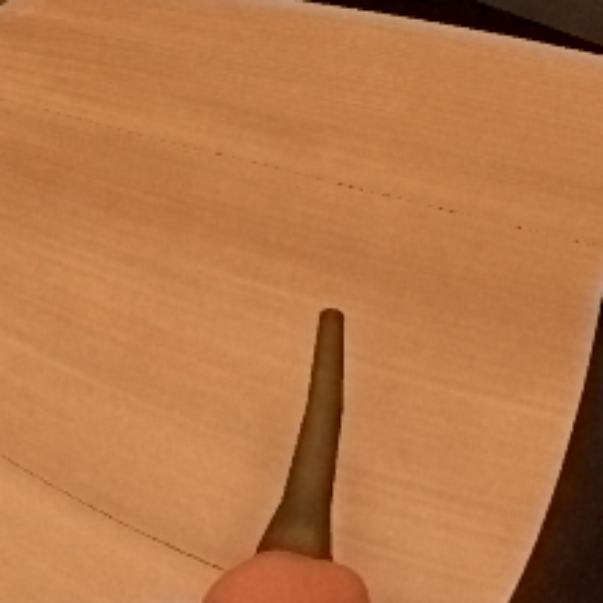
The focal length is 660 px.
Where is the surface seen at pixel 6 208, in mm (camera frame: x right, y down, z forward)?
(-129, -36, 268)

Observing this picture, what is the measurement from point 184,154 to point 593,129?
0.19m

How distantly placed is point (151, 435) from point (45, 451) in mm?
36

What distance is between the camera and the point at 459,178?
0.857 feet

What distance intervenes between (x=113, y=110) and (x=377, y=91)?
0.427ft

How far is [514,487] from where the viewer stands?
0.18 m

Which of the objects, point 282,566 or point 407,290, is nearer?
point 282,566

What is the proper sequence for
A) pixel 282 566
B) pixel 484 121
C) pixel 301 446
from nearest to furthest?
1. pixel 282 566
2. pixel 301 446
3. pixel 484 121

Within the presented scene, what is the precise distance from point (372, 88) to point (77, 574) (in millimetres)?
243

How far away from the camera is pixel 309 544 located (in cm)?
11.6

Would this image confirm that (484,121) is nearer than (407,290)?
No

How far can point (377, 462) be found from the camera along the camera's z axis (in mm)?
193

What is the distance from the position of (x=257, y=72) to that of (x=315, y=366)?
213 millimetres

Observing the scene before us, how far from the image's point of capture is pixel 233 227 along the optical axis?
253 mm

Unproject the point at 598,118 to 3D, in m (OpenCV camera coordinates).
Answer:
(0.140, -0.082, 0.279)

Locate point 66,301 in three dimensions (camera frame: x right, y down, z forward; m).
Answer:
(-0.087, 0.002, 0.236)

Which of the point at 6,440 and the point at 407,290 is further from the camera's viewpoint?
the point at 407,290

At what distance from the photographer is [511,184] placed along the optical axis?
0.26 m

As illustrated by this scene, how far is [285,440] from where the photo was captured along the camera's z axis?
200mm

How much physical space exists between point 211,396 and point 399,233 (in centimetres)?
9.4

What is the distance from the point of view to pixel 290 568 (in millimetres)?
108

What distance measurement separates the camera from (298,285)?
0.771 feet

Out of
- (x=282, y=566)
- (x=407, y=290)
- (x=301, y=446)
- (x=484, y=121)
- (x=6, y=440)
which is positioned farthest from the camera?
(x=484, y=121)
